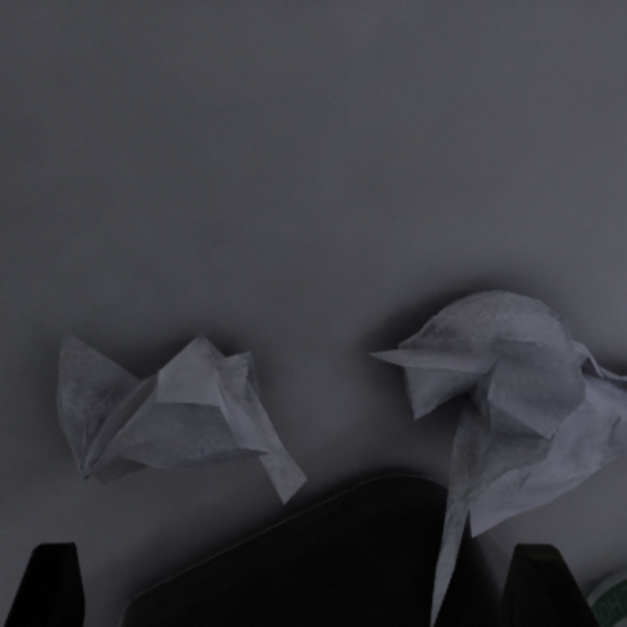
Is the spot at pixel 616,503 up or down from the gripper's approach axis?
The gripper should go down.
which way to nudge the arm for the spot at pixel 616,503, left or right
I'm going with right.
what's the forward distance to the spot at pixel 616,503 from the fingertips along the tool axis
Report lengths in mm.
Looks like 84 mm.
